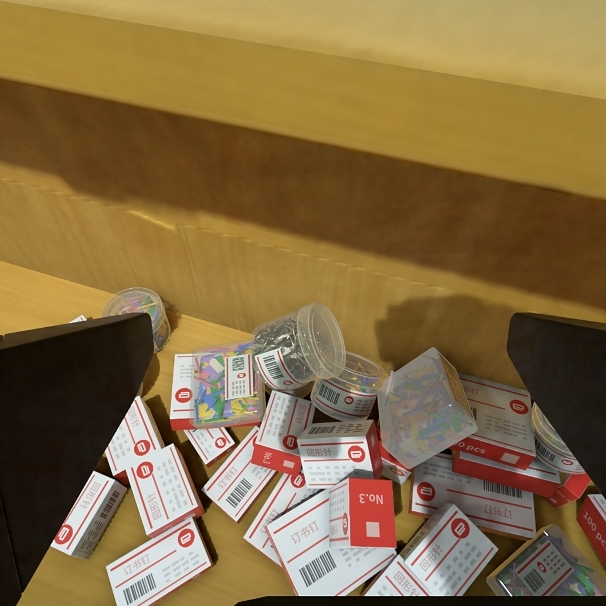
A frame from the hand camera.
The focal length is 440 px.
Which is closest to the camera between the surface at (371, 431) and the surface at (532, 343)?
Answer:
The surface at (532, 343)
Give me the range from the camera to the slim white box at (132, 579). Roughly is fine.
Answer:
~30 cm
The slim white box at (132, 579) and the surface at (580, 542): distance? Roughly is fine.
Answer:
~32 cm
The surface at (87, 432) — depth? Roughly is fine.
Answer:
~8 cm
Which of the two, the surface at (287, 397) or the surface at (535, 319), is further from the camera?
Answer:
The surface at (287, 397)
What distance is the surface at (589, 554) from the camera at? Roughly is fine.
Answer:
~32 cm
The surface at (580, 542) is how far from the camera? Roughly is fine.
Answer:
~32 cm
